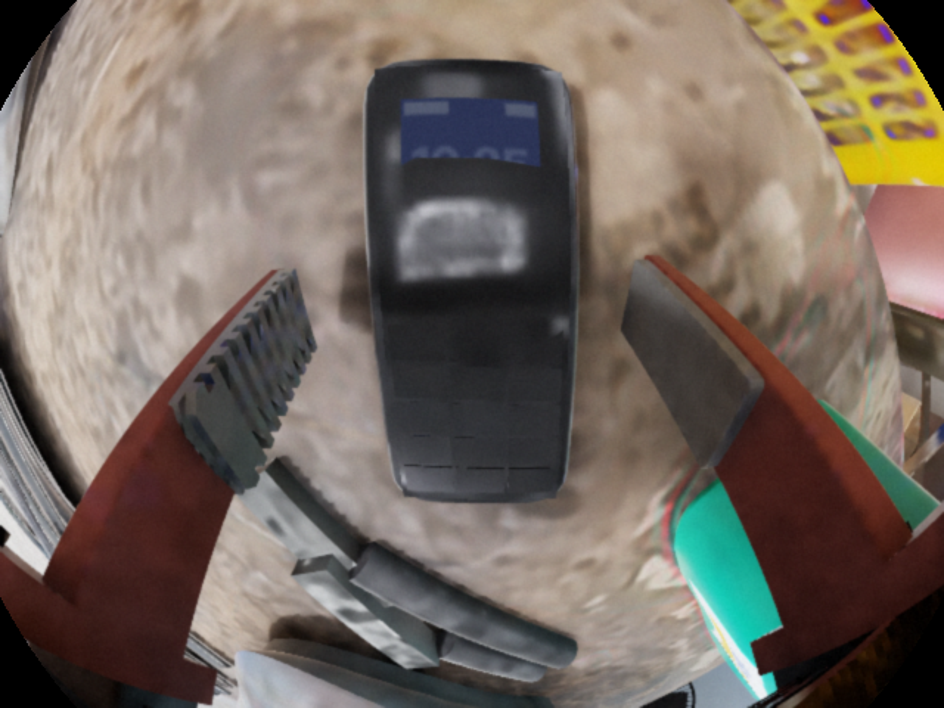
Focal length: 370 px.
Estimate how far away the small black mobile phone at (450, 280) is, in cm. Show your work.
Physical size: about 4.6 cm
Endpoints: (368, 280), (579, 280)
Size in the image = 579 - 368 = 211 px
Distance = focal length * physical size / size in the image = 370 * 4.6 / 211 = 8.1 cm
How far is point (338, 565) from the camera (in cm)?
10.4
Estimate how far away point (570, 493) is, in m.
0.108
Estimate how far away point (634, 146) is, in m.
0.080
